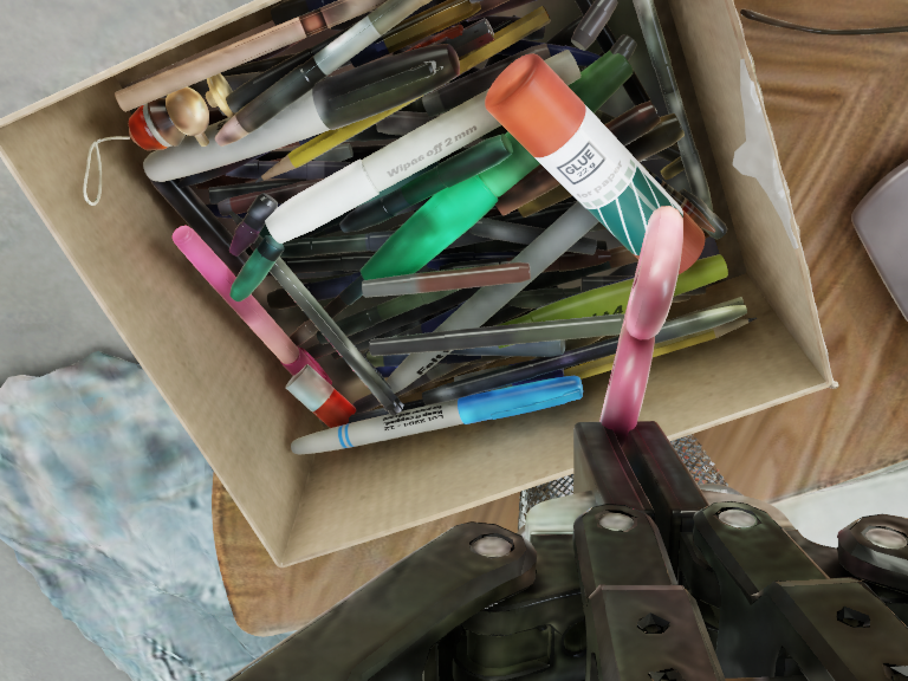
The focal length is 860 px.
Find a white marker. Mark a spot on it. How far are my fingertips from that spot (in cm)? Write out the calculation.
Where the fingertips would meet: pixel (612, 469), depth ≈ 16.9 cm
White marker: pixel (433, 143), depth ≈ 32.4 cm
Ahead = object depth - fingertip depth = 32.4 - 16.9 = 15.5 cm
Right of the fingertips ≈ -3.9 cm
Down from the fingertips ≈ -9.9 cm
Distance = √(ahead² + right² + down²) = √(15.5² + (-3.9)² + (-9.9)²) = 18.8 cm
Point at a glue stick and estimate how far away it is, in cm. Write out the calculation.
Pixel: (621, 202)
Edge pixels: (600, 223), (650, 173)
Size in pixels = √((650 - 600)² + (223 - 173)²) = 71 px
Real size ≈ 2.6 cm
Distance = focal length · real size / size in pixels = 860 · 2.6 / 71 = 31.5 cm
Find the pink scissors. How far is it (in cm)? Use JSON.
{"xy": [633, 342], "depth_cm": 16.2}
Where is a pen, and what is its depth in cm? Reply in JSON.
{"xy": [240, 128], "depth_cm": 31.2}
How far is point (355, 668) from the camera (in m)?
0.093
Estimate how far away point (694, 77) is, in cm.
36.0
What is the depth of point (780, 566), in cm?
11.0
